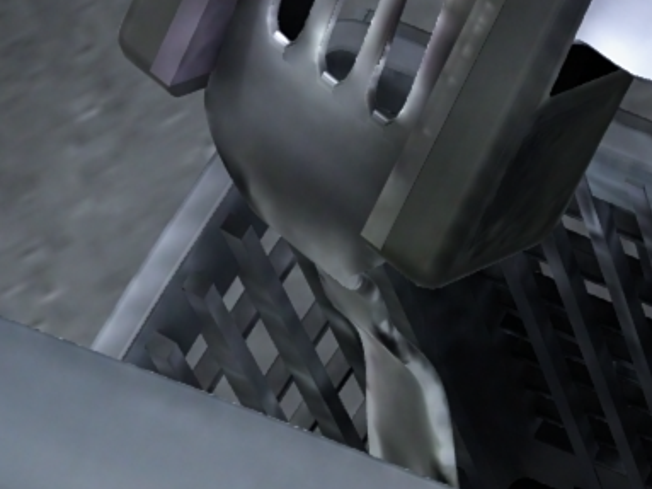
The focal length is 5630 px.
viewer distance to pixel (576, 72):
480 millimeters.
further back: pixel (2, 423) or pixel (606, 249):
Pixel (606, 249).
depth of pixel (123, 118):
707 millimeters.
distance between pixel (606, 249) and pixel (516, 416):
73 millimeters.
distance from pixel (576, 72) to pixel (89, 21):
238 millimeters.
